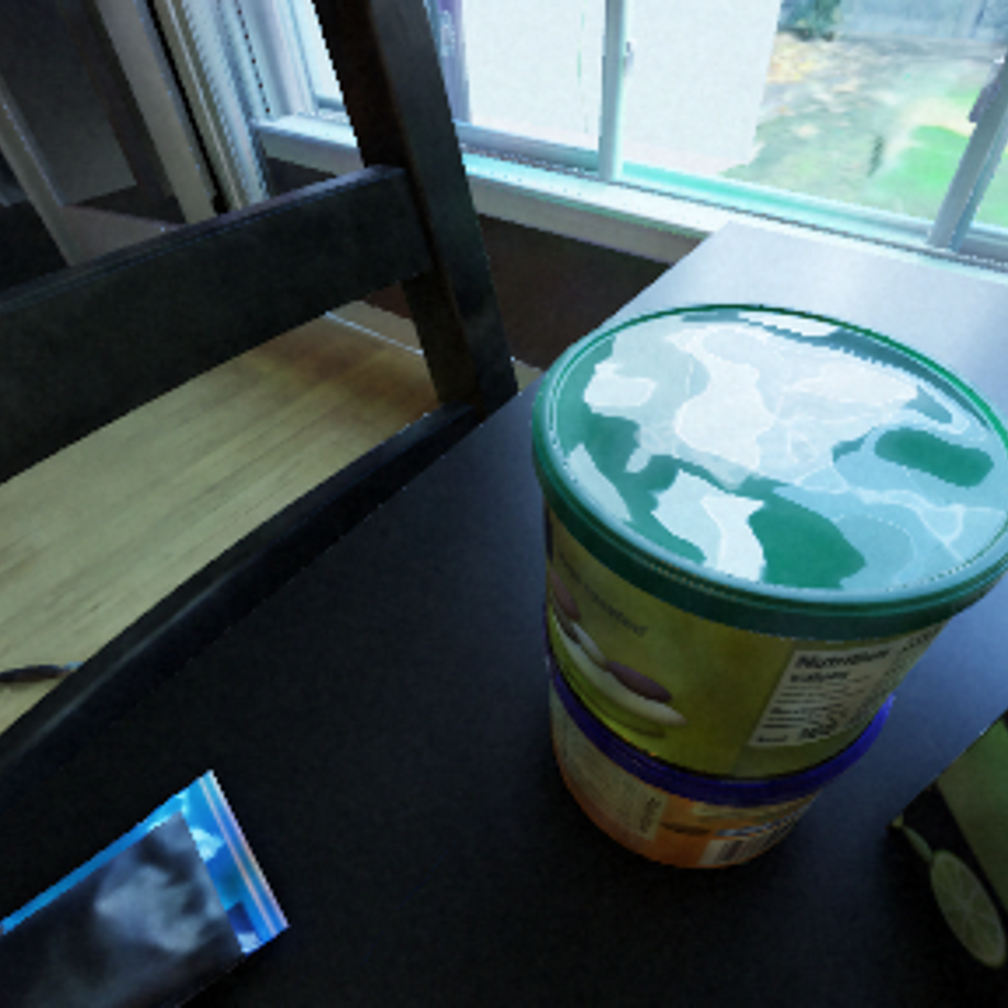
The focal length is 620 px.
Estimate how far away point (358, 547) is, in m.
0.258
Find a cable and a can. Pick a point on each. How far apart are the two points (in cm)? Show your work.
Cable: at (15, 677), depth ≈ 101.1 cm
Can: at (782, 729), depth ≈ 11.1 cm
Gap across the image ≈ 96.5 cm
Depth gap = 101.1 - 11.1 = 90.0 cm
Straight-line distance = √(gap across the image² + depth gap²) = √(96.5² + 90.0²) = 132.0 cm
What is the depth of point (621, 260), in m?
1.216
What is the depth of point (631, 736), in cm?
13.0
